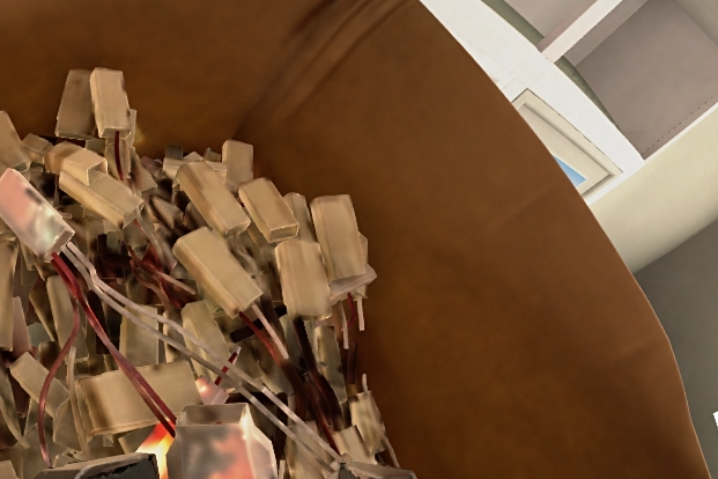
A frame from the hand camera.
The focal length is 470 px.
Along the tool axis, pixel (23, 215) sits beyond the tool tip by 40 millimetres.
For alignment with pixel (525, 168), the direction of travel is right.
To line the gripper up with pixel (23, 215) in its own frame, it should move 67 millimetres to the left and 50 millimetres up.
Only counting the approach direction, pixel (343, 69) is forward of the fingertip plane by 142 millimetres.
